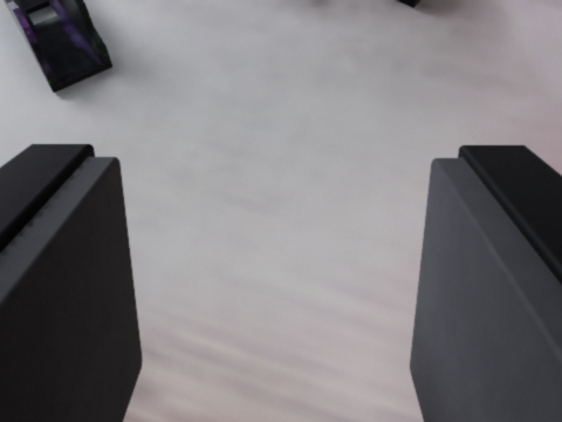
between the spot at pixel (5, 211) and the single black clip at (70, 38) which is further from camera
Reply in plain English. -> The single black clip at (70, 38) is farther.
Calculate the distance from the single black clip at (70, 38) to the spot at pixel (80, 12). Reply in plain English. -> Best guess: 1.4 centimeters.
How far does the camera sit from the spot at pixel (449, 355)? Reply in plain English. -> Roughly 5.5 centimeters from the viewpoint.
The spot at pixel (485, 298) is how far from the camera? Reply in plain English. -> That's 4.5 centimeters.
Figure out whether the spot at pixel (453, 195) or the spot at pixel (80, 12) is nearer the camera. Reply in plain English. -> The spot at pixel (453, 195) is in front.
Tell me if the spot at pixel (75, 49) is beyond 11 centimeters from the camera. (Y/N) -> Y.
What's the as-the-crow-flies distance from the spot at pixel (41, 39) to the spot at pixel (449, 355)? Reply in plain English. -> It's about 14.7 centimeters.
